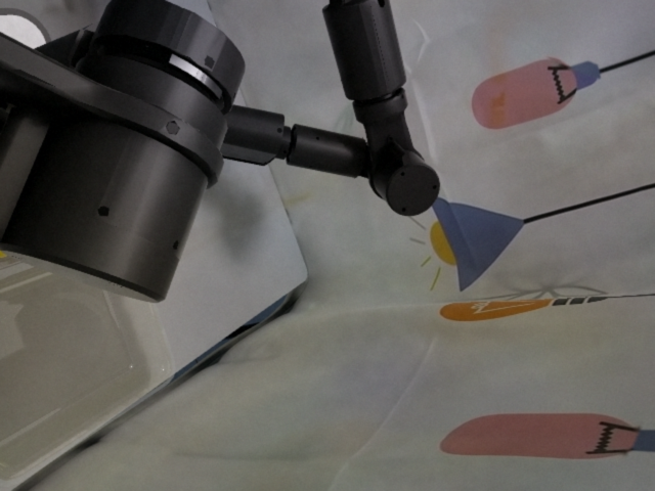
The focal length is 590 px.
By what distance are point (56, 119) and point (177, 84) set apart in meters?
0.043

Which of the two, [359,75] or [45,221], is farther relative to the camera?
[359,75]

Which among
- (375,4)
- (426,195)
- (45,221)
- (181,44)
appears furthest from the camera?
(426,195)

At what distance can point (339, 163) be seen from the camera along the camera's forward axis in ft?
2.169

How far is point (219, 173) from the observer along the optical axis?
229 mm

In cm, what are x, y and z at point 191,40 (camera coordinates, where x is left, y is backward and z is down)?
(4.8, -21.1, -7.3)

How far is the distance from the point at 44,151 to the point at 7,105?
0.063ft

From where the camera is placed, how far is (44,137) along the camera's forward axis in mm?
202

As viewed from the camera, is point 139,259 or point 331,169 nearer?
point 139,259

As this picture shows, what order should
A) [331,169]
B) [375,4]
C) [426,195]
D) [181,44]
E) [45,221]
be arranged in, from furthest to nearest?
[331,169] → [426,195] → [375,4] → [181,44] → [45,221]

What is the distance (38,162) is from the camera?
0.200m

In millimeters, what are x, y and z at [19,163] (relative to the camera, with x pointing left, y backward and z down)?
(102, -198, -27)

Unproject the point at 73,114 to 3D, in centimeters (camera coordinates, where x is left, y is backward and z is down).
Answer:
(8.5, -19.7, -4.4)

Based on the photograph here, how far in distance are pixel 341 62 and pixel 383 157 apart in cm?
11.4

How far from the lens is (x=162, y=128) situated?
19.8cm

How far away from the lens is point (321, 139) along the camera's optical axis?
25.66 inches

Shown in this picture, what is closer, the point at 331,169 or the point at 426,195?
the point at 426,195

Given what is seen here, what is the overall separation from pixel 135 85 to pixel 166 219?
0.152 feet

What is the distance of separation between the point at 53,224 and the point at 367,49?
441 millimetres

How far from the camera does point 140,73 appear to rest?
0.661 ft

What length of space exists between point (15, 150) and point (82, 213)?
0.111 feet

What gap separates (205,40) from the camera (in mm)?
214

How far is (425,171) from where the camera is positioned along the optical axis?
0.612 metres
